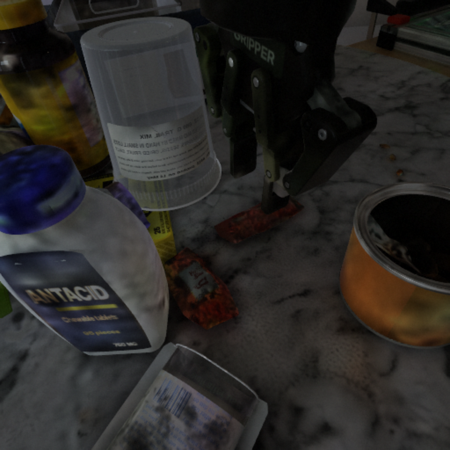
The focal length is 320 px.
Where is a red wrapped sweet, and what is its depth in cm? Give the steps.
Pixel: (201, 297)
Edges: (176, 301), (218, 277)
Size in the image = √((218 - 176)² + (301 - 277)²) = 48 px
True size ≈ 3.5 cm
Distance = focal length × true size / size in the image = 320 × 3.5 / 48 = 23.3 cm
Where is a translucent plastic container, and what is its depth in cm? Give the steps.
Pixel: (166, 115)
Edges: (132, 18), (176, 209)
Size in the image = √((176 - 132)² + (209 - 18)²) = 196 px
True size ≈ 16.5 cm
Distance = focal length × true size / size in the image = 320 × 16.5 / 196 = 26.9 cm
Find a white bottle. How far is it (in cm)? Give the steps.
Pixel: (109, 299)
Edges: (33, 314), (156, 248)
Size in the image = √((156 - 33)² + (314 - 248)²) = 140 px
True size ≈ 7.0 cm
Distance = focal length × true size / size in the image = 320 × 7.0 / 140 = 16.0 cm
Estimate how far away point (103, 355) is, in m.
0.210
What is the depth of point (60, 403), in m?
0.191
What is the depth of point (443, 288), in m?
0.151
